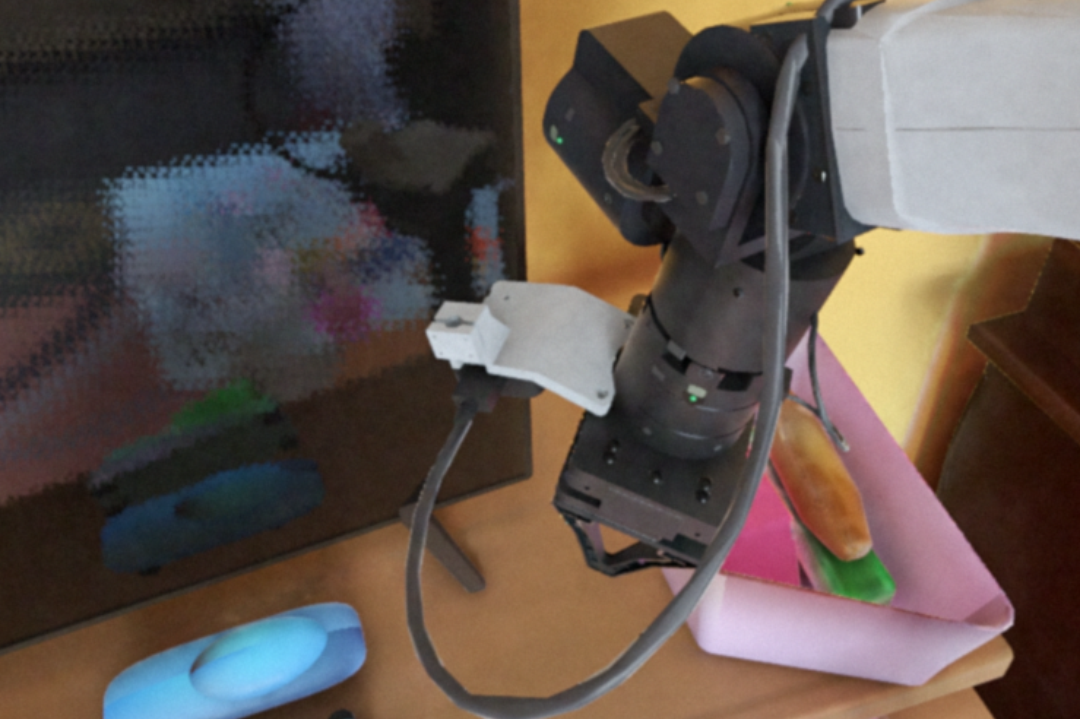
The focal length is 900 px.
> How much jaw opening does the pale blue toy car require?
approximately 47 mm
